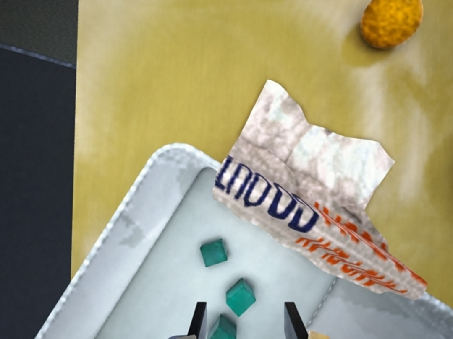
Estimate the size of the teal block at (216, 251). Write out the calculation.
True span ≈ 3.5 cm
Edges: (202, 256), (225, 249)
Span in the image = √((225 - 202)² + (256 - 249)²) = 24 px
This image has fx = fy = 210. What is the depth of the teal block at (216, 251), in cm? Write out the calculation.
Distance from the camera = focal length × true span / span in the image = 210 × 3.5 / 24 = 30.6 cm
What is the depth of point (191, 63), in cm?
33.8
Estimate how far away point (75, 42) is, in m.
1.39
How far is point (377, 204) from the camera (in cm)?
32.4
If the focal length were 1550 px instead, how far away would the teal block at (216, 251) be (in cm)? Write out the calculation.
Distance from the camera = focal length × true span / span in the image = 1550 × 3.5 / 24 = 226.0 cm
